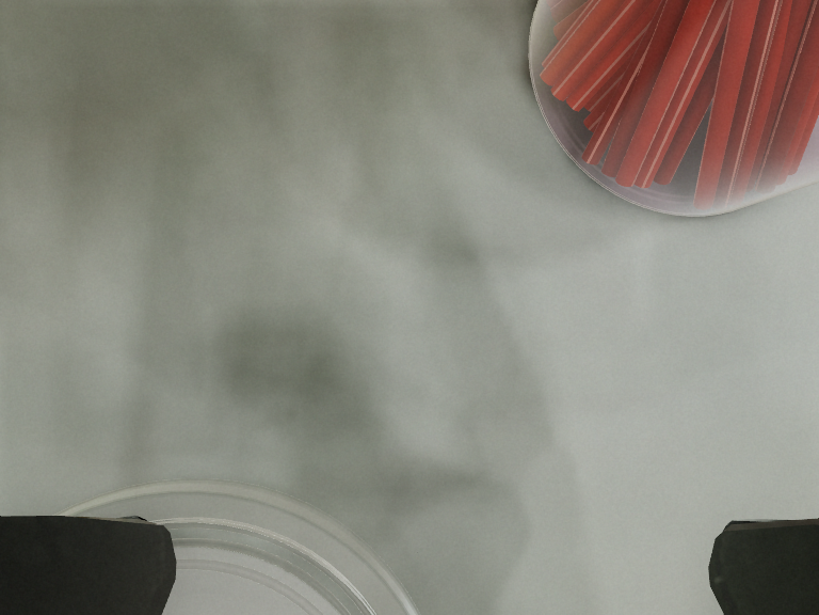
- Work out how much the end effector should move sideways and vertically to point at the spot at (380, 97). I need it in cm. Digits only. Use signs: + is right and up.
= -1.2, 5.9
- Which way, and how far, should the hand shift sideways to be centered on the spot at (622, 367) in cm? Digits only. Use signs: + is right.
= 4.8
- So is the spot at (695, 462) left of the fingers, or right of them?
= right
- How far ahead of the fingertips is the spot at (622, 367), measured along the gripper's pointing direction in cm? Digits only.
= 5.3
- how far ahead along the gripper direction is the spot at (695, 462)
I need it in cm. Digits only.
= 4.4
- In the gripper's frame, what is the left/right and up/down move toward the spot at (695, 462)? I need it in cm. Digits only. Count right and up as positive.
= 6.6, -2.4
